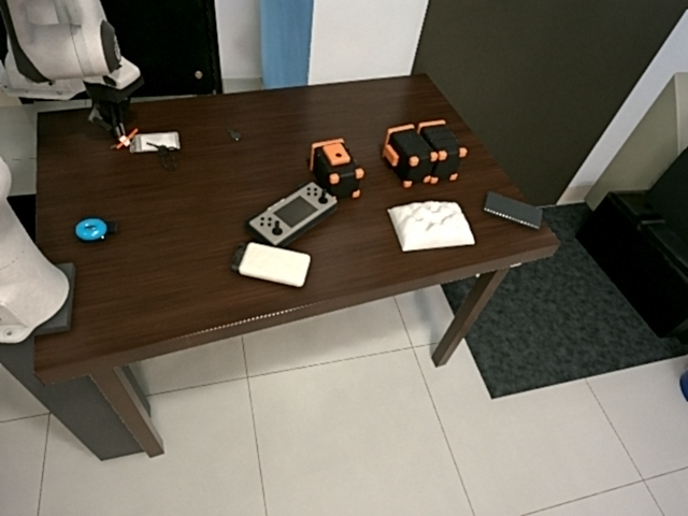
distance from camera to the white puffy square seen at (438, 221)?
107.5 cm
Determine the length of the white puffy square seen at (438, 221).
16.3 cm
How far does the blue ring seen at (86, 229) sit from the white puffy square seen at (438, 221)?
74.0 cm
